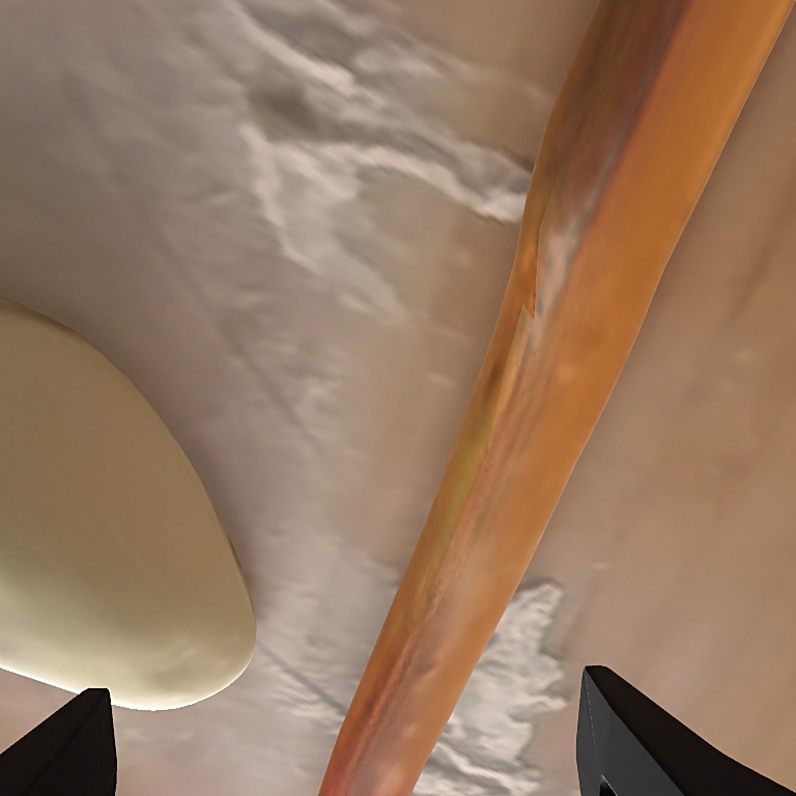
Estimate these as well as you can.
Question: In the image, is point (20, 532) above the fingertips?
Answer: Yes.

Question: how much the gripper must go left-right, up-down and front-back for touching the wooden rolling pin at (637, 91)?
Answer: Right 4.5 cm, up 6.5 cm, forward 7.1 cm.

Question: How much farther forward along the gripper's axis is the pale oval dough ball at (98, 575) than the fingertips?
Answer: 7.7 cm.

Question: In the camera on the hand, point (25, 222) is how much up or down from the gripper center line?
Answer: Up 3.3 cm.

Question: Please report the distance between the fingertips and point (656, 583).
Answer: 13.3 cm.

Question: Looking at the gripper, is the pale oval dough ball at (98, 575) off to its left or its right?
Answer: Left.

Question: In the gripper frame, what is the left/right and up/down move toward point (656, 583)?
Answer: Right 6.7 cm, down 4.8 cm.

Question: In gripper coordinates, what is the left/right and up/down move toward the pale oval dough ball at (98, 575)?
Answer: Left 4.8 cm, down 2.8 cm.

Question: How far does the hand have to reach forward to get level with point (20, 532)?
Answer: 7.4 cm.

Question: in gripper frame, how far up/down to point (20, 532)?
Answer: Down 1.7 cm.

